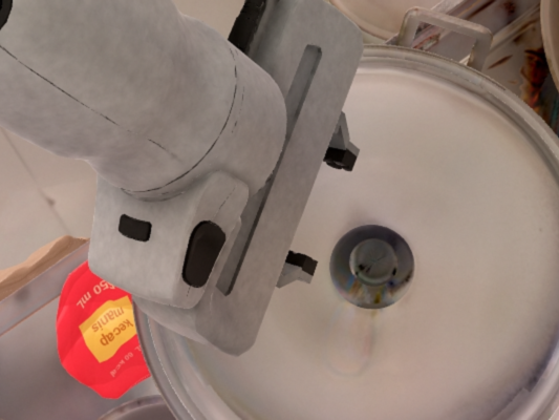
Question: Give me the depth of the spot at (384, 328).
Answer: 626 mm

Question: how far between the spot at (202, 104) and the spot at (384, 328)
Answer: 295 mm

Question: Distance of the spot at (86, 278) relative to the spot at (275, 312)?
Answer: 438 mm

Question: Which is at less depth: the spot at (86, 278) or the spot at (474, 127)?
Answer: The spot at (474, 127)

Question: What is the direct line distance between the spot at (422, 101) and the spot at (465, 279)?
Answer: 135 mm

